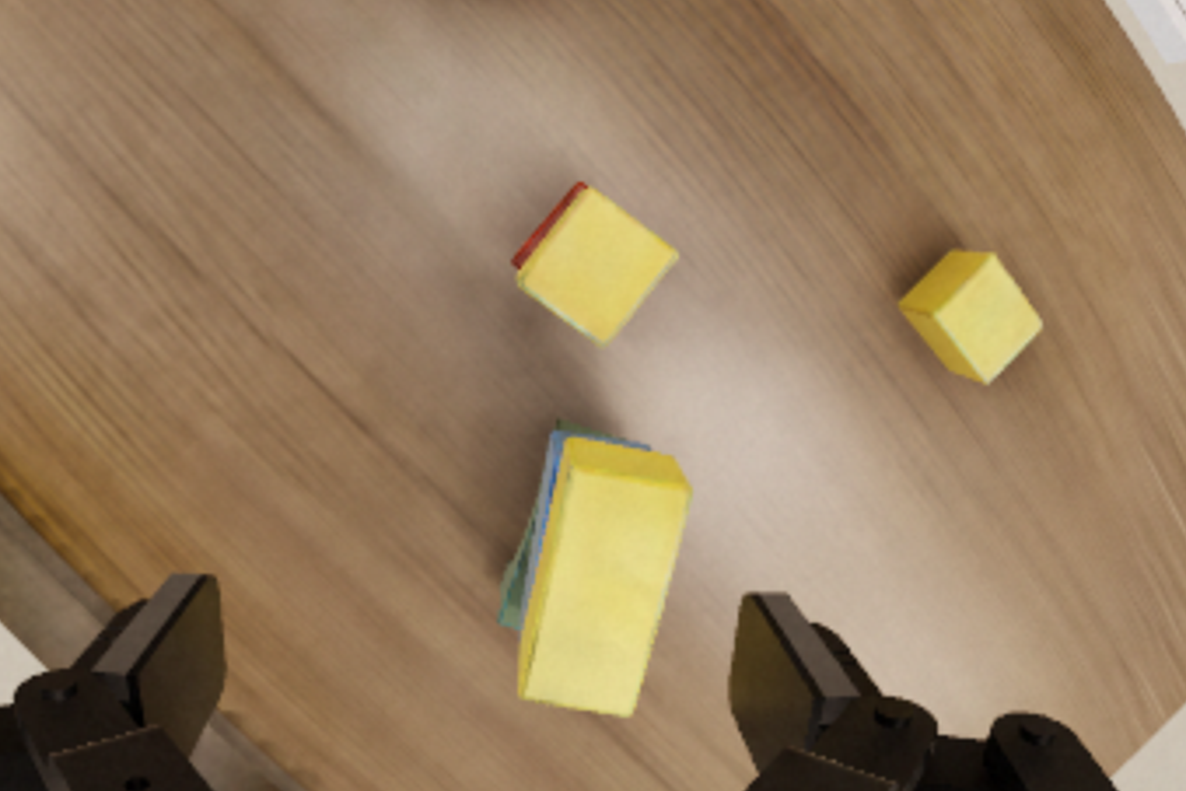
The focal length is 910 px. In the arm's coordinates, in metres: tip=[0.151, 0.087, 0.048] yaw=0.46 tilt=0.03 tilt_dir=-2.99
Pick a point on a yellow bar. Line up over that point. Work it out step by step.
Yellow bar: pixel (610, 558)
Where the gripper would land: (501, 429)
Error right in the image ≈ 0.028 m
Error up in the image ≈ -0.008 m
Image right, in the arm's axes = (cos(yaw), sin(yaw)) = (cos(0.46), sin(0.46)) = (0.896, 0.444)
Image up, in the arm's axes = (-sin(yaw), cos(yaw)) = (-0.444, 0.896)
Move = error right · image right + error up · image up = 0.028 · (0.896, 0.444) + (-0.008) · (-0.444, 0.896) = (0.029, 0.005) m
Target = tip + move = (0.151, 0.087) + (0.029, 0.005) = (0.180, 0.092) m
Length of the move = √(0.029² + 0.005²) = 0.029 m
Lined up to begin with (within 0.02 m)? 0.029 ≥ 0.02, so no
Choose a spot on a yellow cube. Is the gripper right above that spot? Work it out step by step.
Yellow cube: pixel (561, 274)
Where the gripper would land: (501, 429)
Error right in the image ≈ 0.014 m
Error up in the image ≈ 0.053 m
Image right, in the arm's axes = (cos(yaw), sin(yaw)) = (cos(0.46), sin(0.46)) = (0.896, 0.444)
Image up, in the arm's axes = (-sin(yaw), cos(yaw)) = (-0.444, 0.896)
Move = error right · image right + error up · image up = 0.014 · (0.896, 0.444) + 0.053 · (-0.444, 0.896) = (-0.011, 0.054) m
Target = tip + move = (0.151, 0.087) + (-0.011, 0.054) = (0.140, 0.141) m
Length of the move = √((-0.011)² + 0.054²) = 0.055 m
Lined up (within 0.02 m)? 0.055 ≥ 0.02, so no
